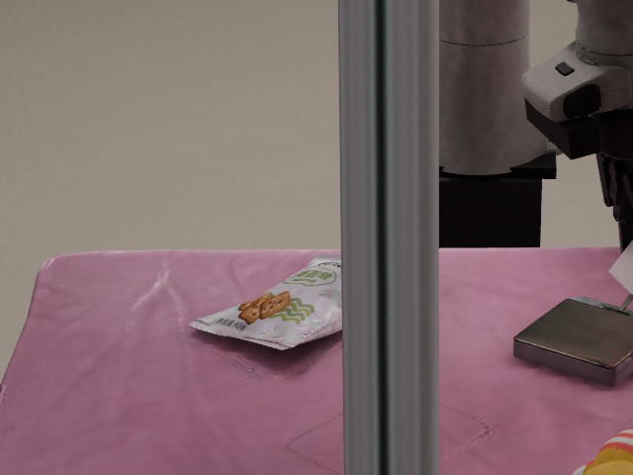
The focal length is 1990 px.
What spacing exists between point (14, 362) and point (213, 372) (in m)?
0.180

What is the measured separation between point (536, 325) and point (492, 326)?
55mm

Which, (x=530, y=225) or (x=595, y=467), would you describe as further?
(x=530, y=225)

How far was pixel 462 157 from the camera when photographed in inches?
83.18

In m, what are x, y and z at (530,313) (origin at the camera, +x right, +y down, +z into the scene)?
(0.197, 0.070, 1.836)

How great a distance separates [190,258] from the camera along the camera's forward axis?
195.6 centimetres

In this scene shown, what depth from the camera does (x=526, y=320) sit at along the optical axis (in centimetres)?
182.3

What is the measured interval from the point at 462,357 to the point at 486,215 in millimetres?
396

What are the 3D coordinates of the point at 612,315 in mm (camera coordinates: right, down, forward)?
(266, 70, 1787)

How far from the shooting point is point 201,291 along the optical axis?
1891 millimetres

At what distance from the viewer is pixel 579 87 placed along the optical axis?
153.9 centimetres

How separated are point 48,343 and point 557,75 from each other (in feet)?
1.776

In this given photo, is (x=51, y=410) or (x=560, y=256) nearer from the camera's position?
(x=51, y=410)

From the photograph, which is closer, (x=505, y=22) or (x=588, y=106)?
(x=588, y=106)

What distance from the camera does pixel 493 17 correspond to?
2.056 metres

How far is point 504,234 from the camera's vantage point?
2.140m

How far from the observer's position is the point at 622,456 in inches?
56.88
